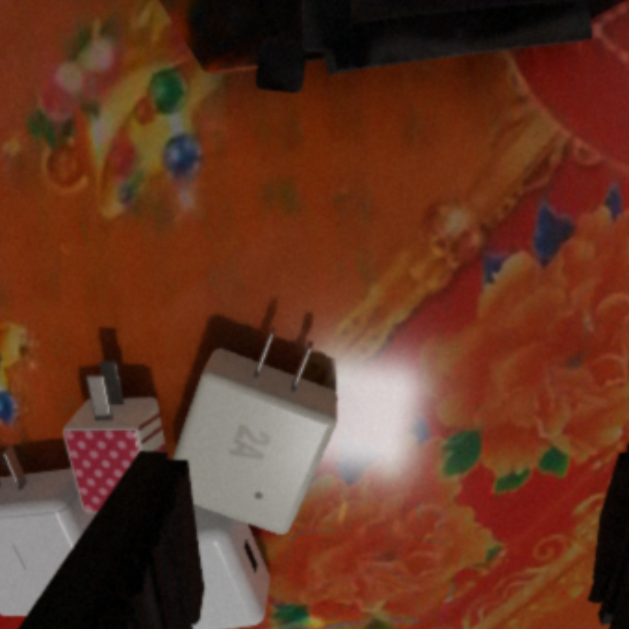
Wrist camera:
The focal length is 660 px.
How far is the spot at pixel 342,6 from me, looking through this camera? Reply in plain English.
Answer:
Around 146 millimetres.
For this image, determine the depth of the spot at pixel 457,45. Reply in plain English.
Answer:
Its depth is about 155 millimetres.
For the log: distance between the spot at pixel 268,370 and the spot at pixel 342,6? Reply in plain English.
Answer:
That's roughly 118 millimetres.
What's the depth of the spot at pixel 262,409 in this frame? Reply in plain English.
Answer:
Looks like 201 millimetres.
